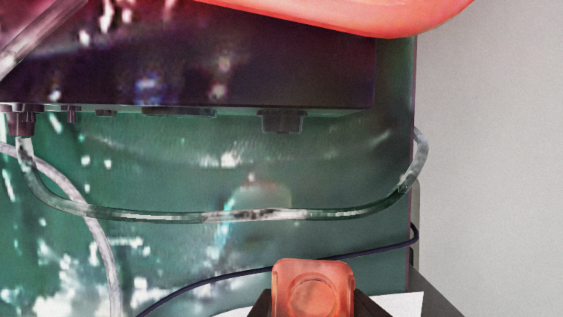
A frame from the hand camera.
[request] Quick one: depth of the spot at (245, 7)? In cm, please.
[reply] 8.1cm
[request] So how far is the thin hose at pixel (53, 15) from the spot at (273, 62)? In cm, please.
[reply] 7.6cm
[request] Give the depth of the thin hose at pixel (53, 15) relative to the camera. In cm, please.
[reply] 9.8cm
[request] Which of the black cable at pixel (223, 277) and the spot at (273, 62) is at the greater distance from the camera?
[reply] The black cable at pixel (223, 277)
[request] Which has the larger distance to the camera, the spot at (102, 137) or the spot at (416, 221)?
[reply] The spot at (416, 221)
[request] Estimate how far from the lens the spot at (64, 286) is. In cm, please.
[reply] 17.8cm
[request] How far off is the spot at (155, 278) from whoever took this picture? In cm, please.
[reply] 17.9cm
